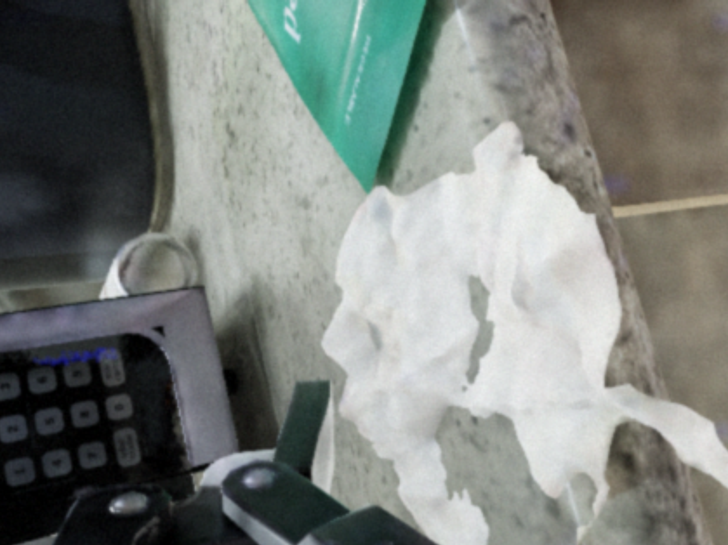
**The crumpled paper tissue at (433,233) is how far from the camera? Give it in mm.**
215

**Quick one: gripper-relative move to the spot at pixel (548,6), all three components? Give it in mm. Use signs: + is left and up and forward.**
-13, 89, 71

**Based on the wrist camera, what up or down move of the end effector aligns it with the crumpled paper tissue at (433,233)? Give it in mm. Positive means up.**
27

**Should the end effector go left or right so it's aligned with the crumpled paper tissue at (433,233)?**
left

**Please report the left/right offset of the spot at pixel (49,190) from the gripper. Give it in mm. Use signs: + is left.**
254

